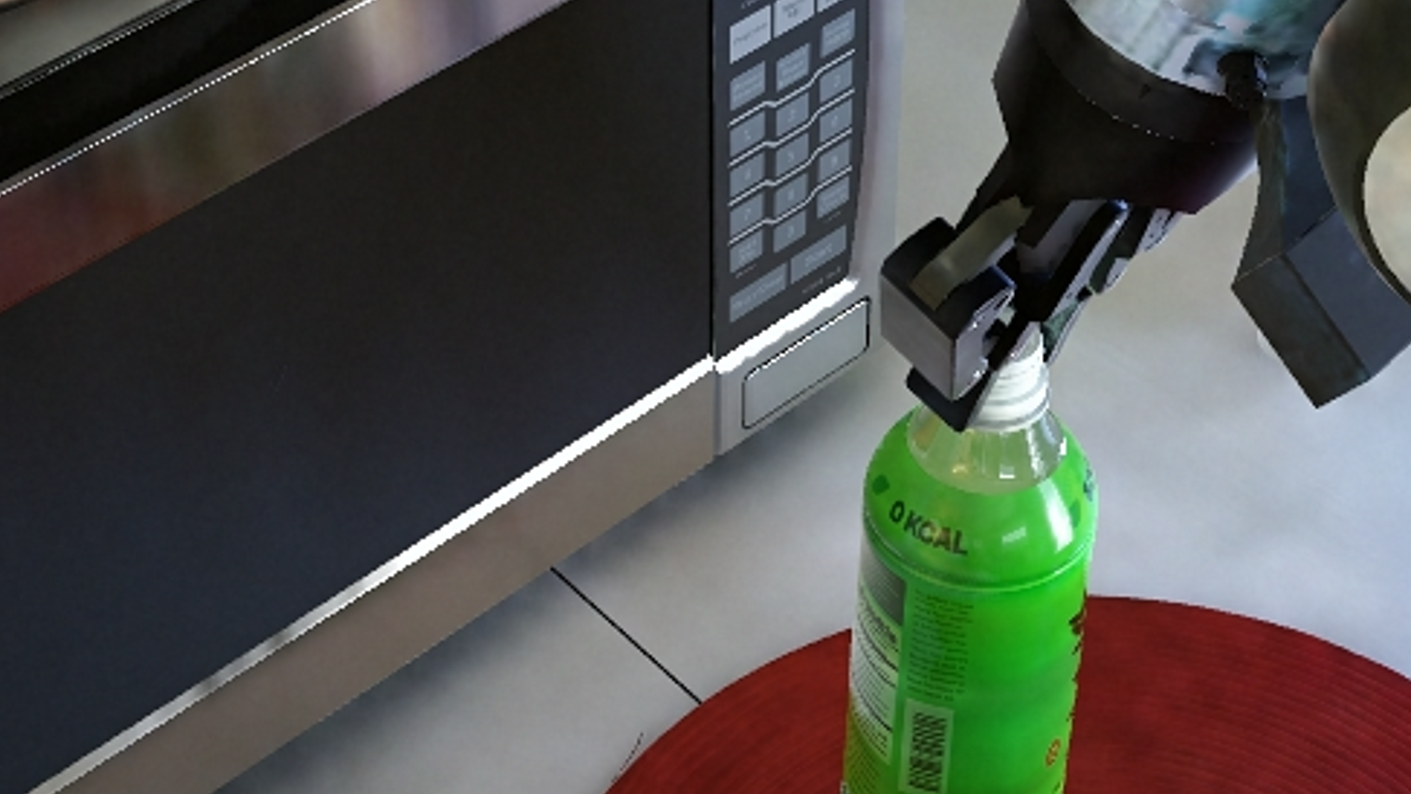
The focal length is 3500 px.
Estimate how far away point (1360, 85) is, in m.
0.676
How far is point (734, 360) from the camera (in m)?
1.224
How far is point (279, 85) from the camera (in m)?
0.986
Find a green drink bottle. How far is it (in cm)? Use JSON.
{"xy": [974, 589], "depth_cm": 97.5}
